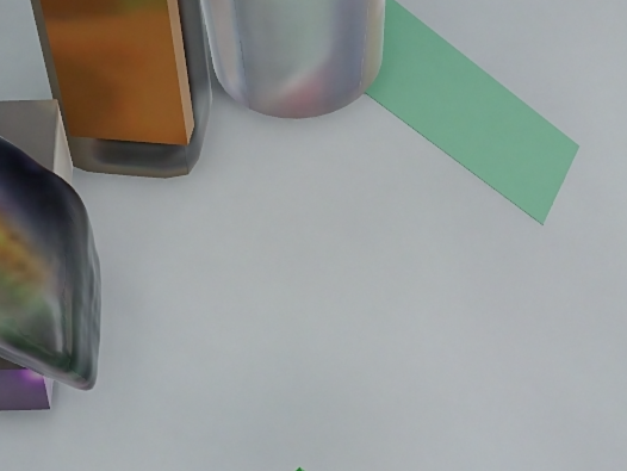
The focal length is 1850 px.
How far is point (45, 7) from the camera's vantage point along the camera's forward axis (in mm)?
750

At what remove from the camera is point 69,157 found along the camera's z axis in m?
0.83

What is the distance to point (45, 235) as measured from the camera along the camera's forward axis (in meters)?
0.71

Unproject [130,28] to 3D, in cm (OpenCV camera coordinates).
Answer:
(-7.4, -8.4, 75.2)

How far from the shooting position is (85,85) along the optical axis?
785 mm

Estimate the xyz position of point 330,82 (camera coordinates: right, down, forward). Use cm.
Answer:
(0.8, -6.9, 83.2)

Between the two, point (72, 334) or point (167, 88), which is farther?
point (167, 88)

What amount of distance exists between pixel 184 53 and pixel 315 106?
0.286 feet

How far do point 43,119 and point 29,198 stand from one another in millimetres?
76

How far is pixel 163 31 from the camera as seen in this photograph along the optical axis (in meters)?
0.75

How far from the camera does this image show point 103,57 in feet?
2.52

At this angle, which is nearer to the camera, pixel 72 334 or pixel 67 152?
pixel 72 334

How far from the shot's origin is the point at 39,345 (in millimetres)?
696

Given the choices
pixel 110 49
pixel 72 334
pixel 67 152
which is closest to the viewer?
pixel 72 334

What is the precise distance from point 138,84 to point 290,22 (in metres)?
0.07

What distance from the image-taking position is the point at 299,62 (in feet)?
2.67

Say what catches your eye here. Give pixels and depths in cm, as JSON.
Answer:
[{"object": "dark bottle", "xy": [112, 4], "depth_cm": 74.2}]
